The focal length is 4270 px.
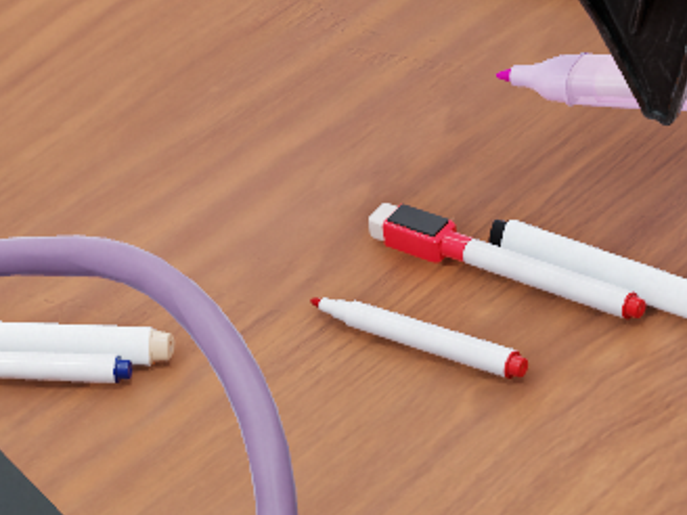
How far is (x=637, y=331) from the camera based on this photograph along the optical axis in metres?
1.483

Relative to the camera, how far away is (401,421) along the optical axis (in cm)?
146.1

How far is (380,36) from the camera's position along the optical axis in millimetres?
1640

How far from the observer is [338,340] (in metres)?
1.500

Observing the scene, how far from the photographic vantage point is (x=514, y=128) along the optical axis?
158.3cm

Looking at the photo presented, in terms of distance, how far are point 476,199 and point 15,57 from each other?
8.42 inches

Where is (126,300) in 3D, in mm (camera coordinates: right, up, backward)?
(-78, -15, -1532)

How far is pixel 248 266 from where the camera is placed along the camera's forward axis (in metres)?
1.539

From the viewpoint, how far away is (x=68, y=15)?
66.06 inches

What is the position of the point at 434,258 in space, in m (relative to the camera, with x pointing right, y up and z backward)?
(0.032, 0.000, -1.523)

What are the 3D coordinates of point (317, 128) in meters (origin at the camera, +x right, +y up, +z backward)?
(-0.010, 0.048, -1.599)

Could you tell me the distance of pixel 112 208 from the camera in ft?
5.172

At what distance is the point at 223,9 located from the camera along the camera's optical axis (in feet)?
5.471

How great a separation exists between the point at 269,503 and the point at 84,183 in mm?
867

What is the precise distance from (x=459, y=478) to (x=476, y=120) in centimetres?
20.0
